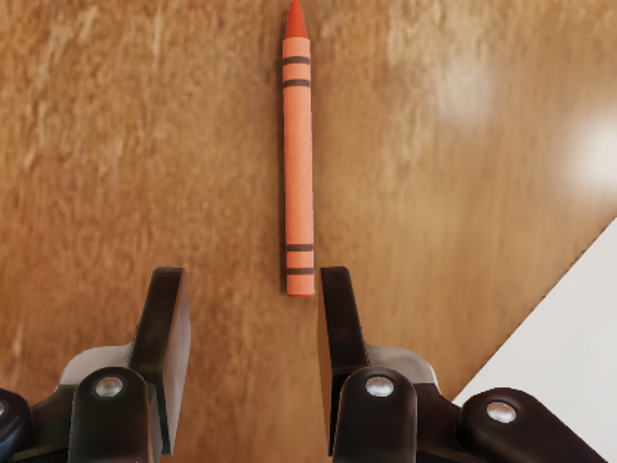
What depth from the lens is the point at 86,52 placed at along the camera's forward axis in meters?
0.217

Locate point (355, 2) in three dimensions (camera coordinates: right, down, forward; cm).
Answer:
(1.4, -6.9, 22.0)

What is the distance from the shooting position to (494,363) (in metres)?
0.217

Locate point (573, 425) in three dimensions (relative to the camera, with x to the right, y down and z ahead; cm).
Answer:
(7.8, 5.7, 21.7)

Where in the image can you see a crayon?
(299, 88)

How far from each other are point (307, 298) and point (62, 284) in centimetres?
7.4

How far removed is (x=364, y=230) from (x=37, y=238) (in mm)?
99

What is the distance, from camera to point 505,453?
10.9cm

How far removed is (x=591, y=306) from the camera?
8.60 inches

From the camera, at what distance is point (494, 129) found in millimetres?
221

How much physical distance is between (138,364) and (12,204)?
0.364ft

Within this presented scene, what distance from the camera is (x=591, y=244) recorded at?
8.70 inches

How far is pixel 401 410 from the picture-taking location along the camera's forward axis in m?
0.114

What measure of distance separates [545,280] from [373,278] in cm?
5.1

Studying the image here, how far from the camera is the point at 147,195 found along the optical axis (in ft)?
0.711
